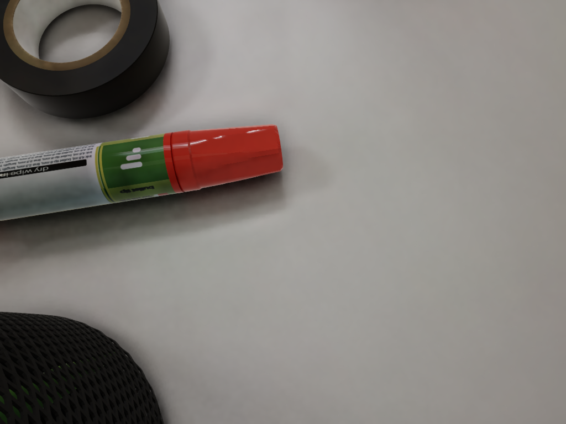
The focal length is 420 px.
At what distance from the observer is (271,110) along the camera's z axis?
0.494 ft

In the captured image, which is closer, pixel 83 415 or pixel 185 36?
pixel 83 415

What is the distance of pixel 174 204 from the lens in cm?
14.1

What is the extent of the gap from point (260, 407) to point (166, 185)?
73mm

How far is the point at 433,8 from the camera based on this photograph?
0.531ft

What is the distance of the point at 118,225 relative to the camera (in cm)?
13.9

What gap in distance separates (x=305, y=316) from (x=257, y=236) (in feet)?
0.099

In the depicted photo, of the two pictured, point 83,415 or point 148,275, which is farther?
point 148,275

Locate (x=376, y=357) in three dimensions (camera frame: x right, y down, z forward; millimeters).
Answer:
(29, 45, 128)

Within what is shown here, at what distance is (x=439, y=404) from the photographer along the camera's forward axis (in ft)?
0.410

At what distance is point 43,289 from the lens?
0.439ft

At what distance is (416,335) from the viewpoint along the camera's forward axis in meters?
0.130

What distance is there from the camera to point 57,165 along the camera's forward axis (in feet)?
0.405

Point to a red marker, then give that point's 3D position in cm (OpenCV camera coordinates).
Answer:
[67,173], at (-6.4, -1.1, 12.3)

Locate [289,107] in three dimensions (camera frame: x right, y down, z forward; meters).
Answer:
(0.002, -0.038, 0.151)

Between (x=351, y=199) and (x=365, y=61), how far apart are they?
5.5 cm

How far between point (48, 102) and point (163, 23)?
49 millimetres

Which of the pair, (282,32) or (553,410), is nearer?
(553,410)
